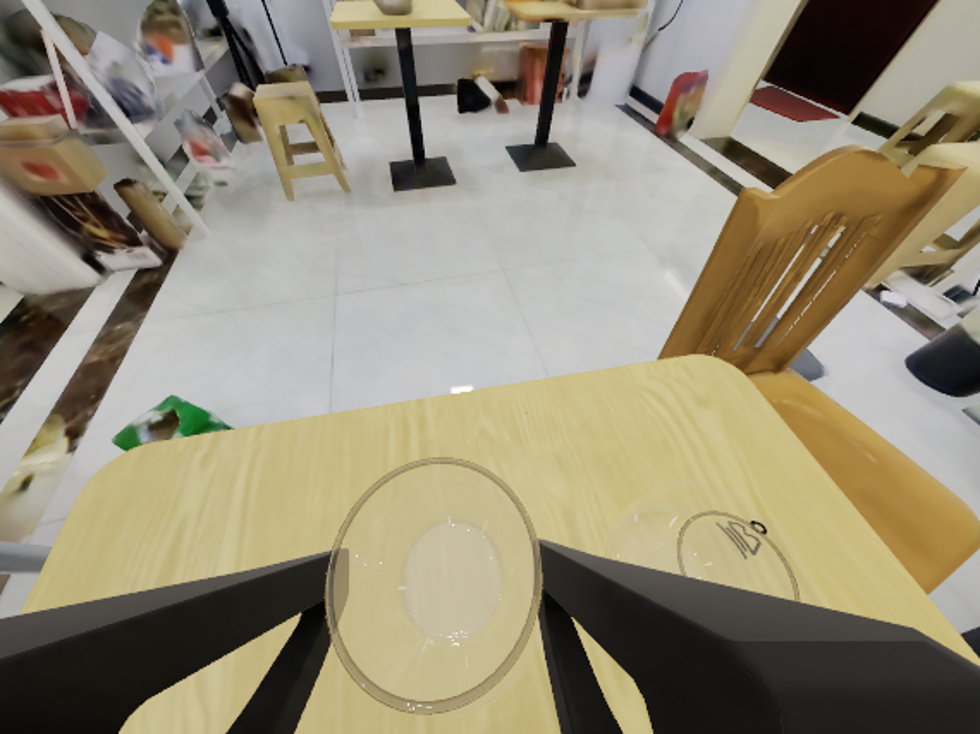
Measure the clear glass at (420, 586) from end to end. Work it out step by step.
Physical size ≈ 5.3 cm
Edges: (325, 586), (541, 586)
Apparent size = 541 − 325 = 216 px
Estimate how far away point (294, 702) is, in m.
0.067
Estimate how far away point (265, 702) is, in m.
0.064
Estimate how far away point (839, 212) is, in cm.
48.1
